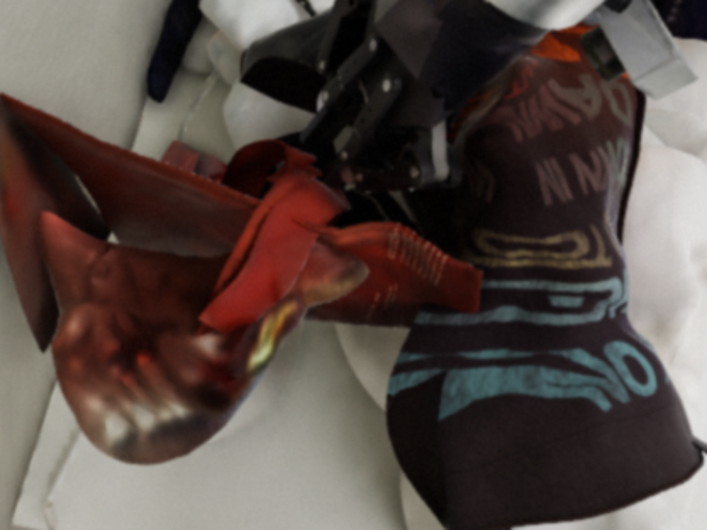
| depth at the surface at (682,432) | 348 millimeters |
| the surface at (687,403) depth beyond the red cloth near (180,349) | 71 millimeters |
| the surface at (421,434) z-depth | 352 millimeters |
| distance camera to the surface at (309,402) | 603 millimeters |
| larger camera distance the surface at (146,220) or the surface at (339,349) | The surface at (339,349) |
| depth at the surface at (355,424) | 601 millimeters |
